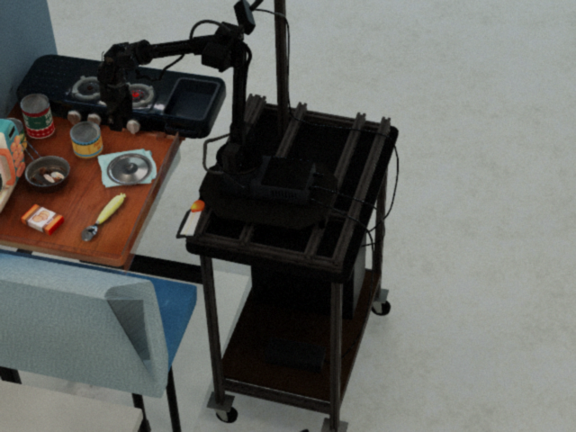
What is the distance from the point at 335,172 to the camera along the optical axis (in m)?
2.54

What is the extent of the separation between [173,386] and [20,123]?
0.71 meters

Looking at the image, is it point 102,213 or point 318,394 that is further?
point 318,394

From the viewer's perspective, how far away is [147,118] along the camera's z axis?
8.587 ft

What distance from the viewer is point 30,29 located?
2763 mm

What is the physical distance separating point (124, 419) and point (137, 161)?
69.8 cm

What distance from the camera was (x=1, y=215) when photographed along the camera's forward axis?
8.083ft

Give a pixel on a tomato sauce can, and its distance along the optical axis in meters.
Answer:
(34, 123), 2.600 meters

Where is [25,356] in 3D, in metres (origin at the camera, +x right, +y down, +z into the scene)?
(-0.556, 0.299, 2.461)

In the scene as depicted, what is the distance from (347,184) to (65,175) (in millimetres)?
622

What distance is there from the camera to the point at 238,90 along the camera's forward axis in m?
2.29

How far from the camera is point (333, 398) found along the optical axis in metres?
2.71

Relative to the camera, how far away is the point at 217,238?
244.1 cm

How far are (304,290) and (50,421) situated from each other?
953mm

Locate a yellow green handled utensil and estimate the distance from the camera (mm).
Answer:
(111,206), 2448 mm

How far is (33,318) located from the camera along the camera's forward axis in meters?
2.35

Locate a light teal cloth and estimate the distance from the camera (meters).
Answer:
[107, 181], 2.523 meters

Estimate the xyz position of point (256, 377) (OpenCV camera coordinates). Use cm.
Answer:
(-7.5, 38.9, 279.3)

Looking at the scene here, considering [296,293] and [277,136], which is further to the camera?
[296,293]

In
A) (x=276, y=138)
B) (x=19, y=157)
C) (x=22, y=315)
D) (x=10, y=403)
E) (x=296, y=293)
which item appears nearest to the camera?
(x=10, y=403)

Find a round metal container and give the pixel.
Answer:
(54,165)

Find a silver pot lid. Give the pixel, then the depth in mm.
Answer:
[138,173], 2534 mm
